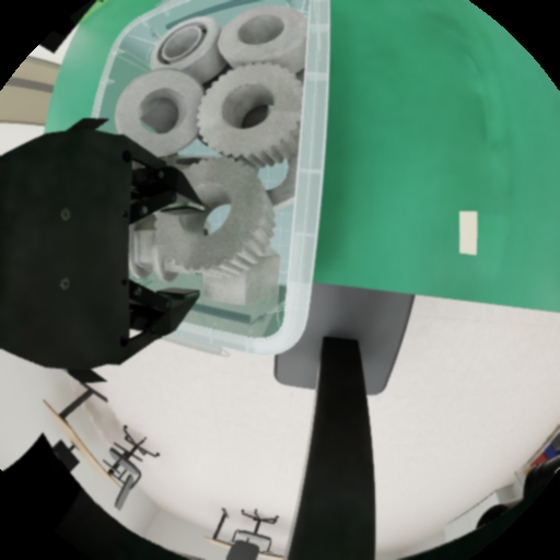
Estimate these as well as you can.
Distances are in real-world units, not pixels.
Q: how far apart the spot at x=226, y=385 and the spot at x=517, y=251
A: roughly 170.8 centimetres
Q: Roughly how far is the spot at x=383, y=438 from the spot at x=473, y=315 in the actual scene?
A: roughly 114.5 centimetres
Q: Please tell me the depth of the spot at x=383, y=438 as seen from the camera.
A: roughly 140.6 centimetres
Q: Which object has the greater depth, the spot at x=473, y=315 or the spot at x=226, y=385?
A: the spot at x=226, y=385
